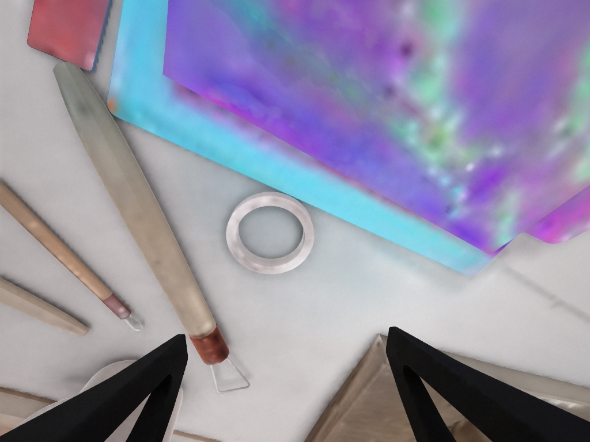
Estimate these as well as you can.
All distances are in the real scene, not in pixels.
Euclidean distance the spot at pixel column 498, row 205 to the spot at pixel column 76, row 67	26.8 centimetres
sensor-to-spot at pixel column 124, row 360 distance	22.3 centimetres
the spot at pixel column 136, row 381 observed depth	7.0 centimetres
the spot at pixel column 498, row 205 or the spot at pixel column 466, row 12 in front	The spot at pixel column 466, row 12
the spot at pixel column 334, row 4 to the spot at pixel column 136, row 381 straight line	17.2 centimetres
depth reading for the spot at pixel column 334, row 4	11.6 centimetres
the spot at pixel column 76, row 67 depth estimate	12.5 centimetres
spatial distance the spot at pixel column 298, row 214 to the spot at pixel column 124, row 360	21.8 centimetres
